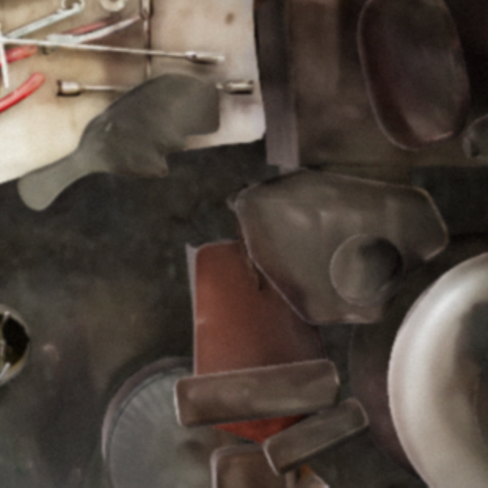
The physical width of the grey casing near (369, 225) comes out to twenty-three centimetres.
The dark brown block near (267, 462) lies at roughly one hundred ninety-four centimetres from the camera.
